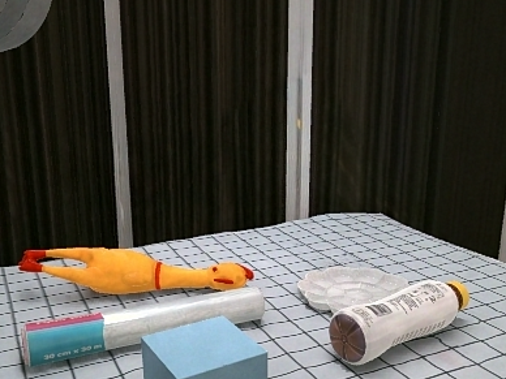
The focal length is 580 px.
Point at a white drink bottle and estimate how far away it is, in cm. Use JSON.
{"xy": [354, 326], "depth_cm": 64.4}
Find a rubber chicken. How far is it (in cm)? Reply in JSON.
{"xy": [116, 262], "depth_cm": 83.6}
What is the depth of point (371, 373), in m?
0.651
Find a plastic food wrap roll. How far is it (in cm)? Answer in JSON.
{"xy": [81, 328], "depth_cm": 66.3}
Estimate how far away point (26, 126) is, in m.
1.135
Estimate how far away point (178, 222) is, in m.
1.512
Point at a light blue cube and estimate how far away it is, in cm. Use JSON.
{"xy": [196, 378], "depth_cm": 38.5}
